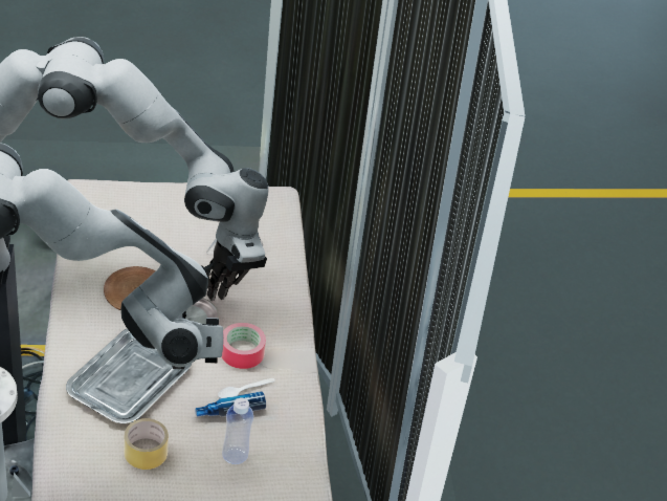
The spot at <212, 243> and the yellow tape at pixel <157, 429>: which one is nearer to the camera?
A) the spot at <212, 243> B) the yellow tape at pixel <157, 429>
B
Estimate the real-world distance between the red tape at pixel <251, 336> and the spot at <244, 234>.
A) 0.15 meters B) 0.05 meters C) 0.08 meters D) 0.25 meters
D
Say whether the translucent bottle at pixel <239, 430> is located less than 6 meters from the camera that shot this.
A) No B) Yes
B
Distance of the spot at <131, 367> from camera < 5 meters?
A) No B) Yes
B
